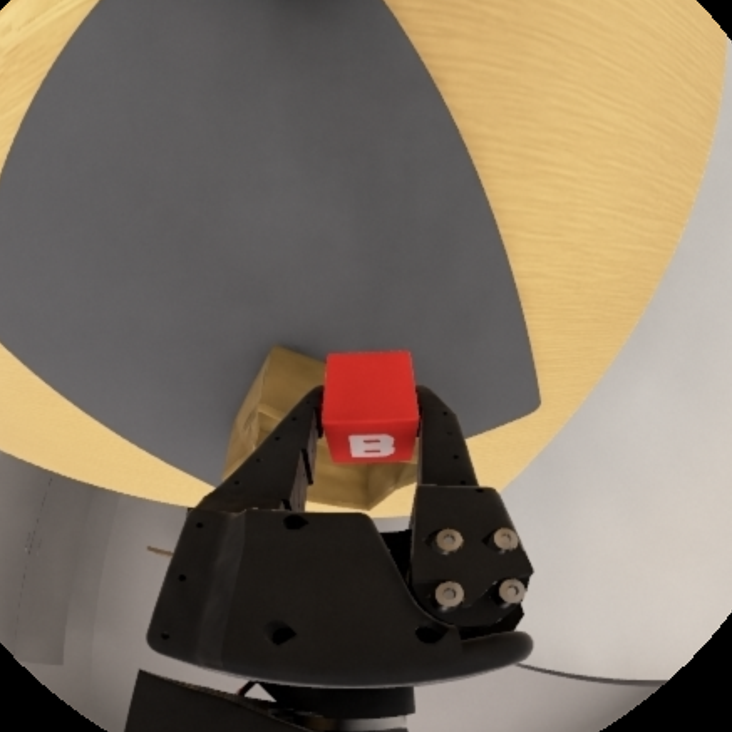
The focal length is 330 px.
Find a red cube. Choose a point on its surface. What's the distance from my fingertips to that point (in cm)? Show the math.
Where the fingertips would meet: at (366, 390), depth ≈ 12.3 cm
Red cube: at (384, 384), depth ≈ 10.4 cm
Forward = object depth − fingertip depth = 10.4 − 12.3 = -1.9 cm
Right of the fingertips ≈ 0.5 cm
Down from the fingertips ≈ -0.5 cm
Total distance = √(forward² + right² + down²) = √((-1.9)² + 0.5² + (-0.5)²) = 2.0 cm
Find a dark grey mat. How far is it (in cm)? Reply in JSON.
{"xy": [188, 218], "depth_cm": 13.3}
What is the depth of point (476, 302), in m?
0.172
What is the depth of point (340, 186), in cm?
12.8
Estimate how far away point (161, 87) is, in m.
0.091
